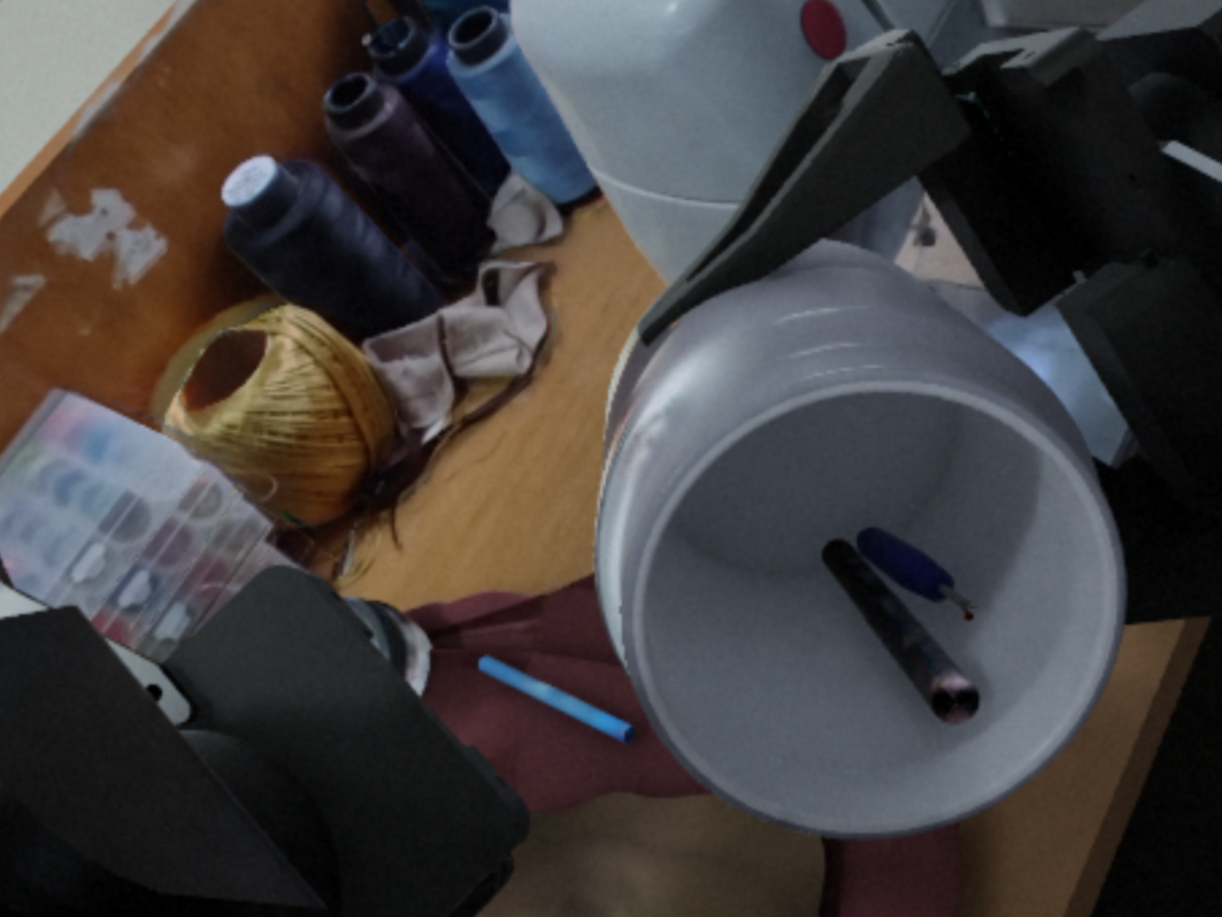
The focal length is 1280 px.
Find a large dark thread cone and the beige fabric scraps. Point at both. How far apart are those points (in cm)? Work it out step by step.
Large dark thread cone: at (325, 263), depth ≈ 67.1 cm
Beige fabric scraps: at (412, 380), depth ≈ 69.3 cm
Offset across the image ≈ 7.3 cm
Depth offset = 69.3 - 67.1 = 2.2 cm
Total distance = √(offset across the image² + depth offset²) = √(7.3² + 2.2²) = 7.6 cm
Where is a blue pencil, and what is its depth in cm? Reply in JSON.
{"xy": [596, 715], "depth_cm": 52.1}
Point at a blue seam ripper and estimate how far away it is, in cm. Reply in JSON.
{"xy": [923, 582], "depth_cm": 27.7}
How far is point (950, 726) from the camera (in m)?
0.237
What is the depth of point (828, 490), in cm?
31.9
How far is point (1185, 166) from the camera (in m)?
0.235
